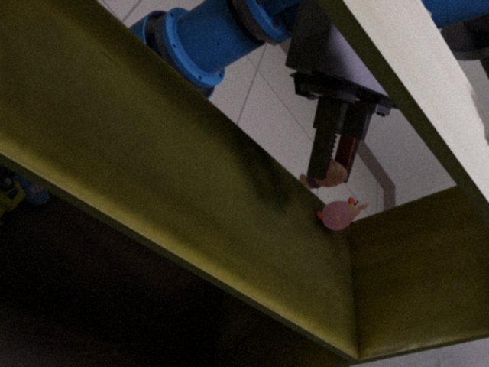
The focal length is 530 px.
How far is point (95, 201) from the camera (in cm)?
28.1
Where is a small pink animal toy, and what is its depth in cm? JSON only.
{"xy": [347, 213], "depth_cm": 48.6}
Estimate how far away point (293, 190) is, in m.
0.475
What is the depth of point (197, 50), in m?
0.796
